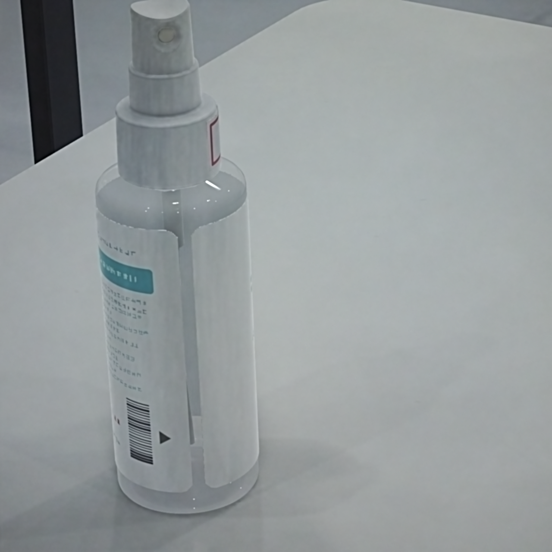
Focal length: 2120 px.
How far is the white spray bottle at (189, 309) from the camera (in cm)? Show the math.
True span ≈ 3.9 cm
Edge pixels: (104, 316), (252, 304)
Span in pixels = √((252 - 104)² + (316 - 304)²) = 148 px
Distance from the camera = focal length · true span / span in pixels = 2120 · 3.9 / 148 = 55.9 cm
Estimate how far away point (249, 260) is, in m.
0.55
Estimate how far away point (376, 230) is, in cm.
72.1
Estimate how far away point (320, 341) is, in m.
0.65
